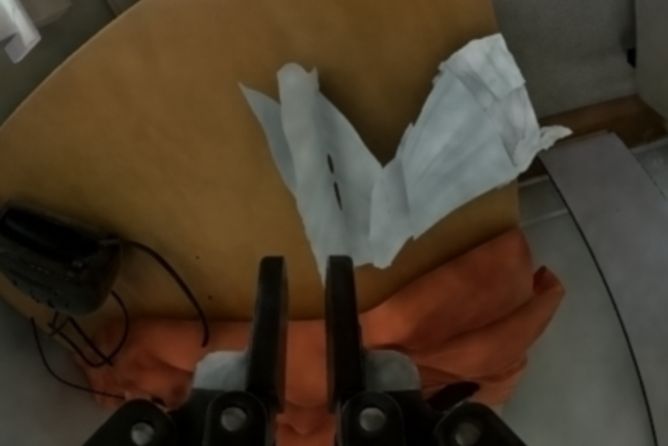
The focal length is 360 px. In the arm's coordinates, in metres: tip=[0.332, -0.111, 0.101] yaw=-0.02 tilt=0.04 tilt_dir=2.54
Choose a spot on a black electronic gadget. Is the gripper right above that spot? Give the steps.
Black electronic gadget: at (69, 255)
Spot straight below the gripper: (311, 172)
Error right in the image ≈ -0.143 m
Error up in the image ≈ -0.058 m
Image right, in the arm's axes = (cos(yaw), sin(yaw)) = (cos(-0.02), sin(-0.02)) = (1.000, -0.020)
Image up, in the arm's axes = (-sin(yaw), cos(yaw)) = (0.020, 1.000)
Move = error right × image right + error up × image up = -0.143 × (1.000, -0.020) + (-0.058) × (0.020, 1.000) = (-0.144, -0.055) m
Goal = tip + move = (0.332, -0.111) + (-0.144, -0.055) = (0.188, -0.166) m
Length of the move = √((-0.144)² + (-0.055)²) = 0.154 m
Lined up (within 0.02 m)? 0.154 ≥ 0.02, so no
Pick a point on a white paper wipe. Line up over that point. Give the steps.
White paper wipe: at (391, 210)
Spot straight below the gripper: (311, 172)
Error right in the image ≈ 0.032 m
Error up in the image ≈ -0.014 m
Image right, in the arm's axes = (cos(yaw), sin(yaw)) = (cos(-0.02), sin(-0.02)) = (1.000, -0.020)
Image up, in the arm's axes = (-sin(yaw), cos(yaw)) = (0.020, 1.000)
Move = error right × image right + error up × image up = 0.032 × (1.000, -0.020) + (-0.014) × (0.020, 1.000) = (0.032, -0.015) m
Goal = tip + move = (0.332, -0.111) + (0.032, -0.015) = (0.364, -0.126) m
Length of the move = √(0.032² + (-0.015)²) = 0.035 m
Lined up to begin with (within 0.02 m)? 0.035 ≥ 0.02, so no
